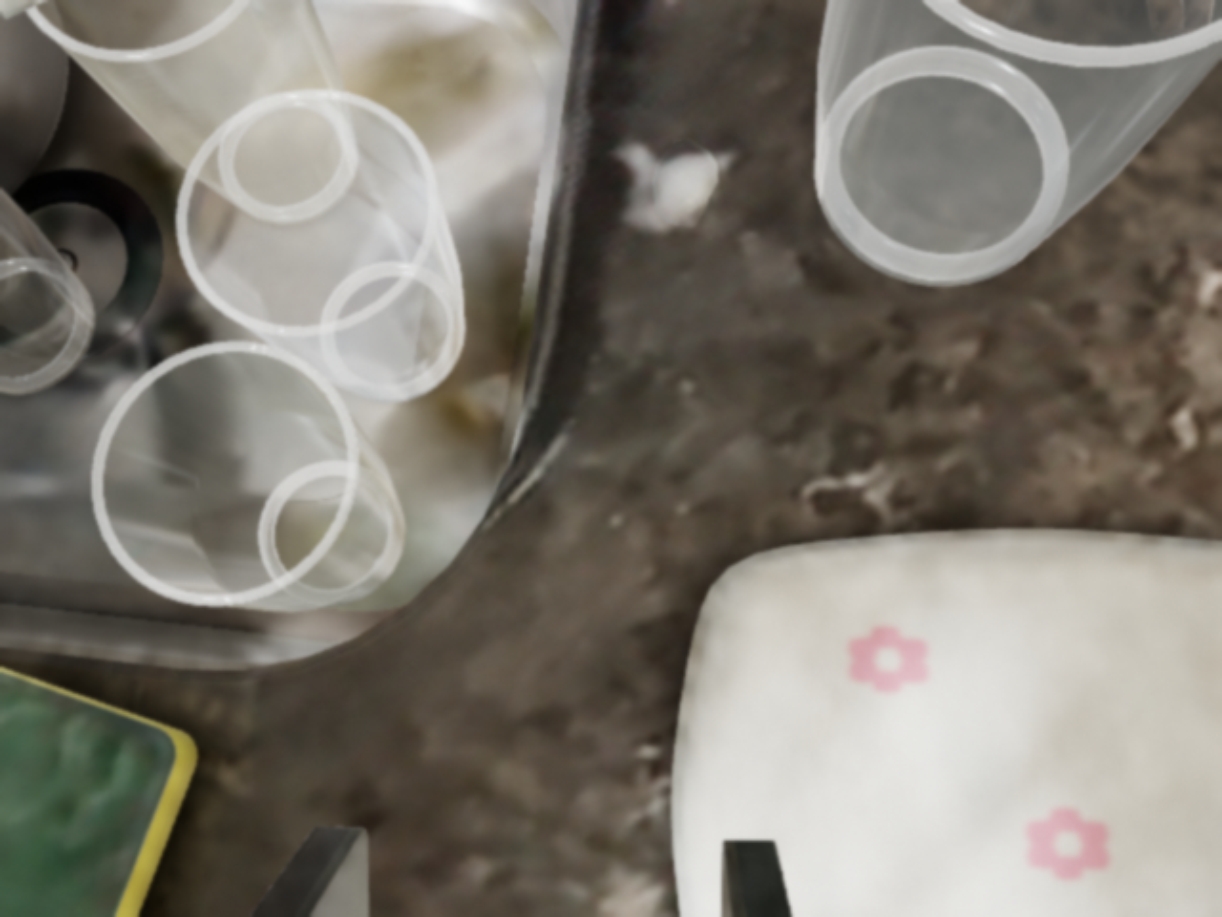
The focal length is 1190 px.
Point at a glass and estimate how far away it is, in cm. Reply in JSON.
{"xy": [241, 438], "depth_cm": 42.7}
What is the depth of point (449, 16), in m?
0.51
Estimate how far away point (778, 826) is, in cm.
28.3
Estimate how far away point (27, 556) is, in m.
0.47
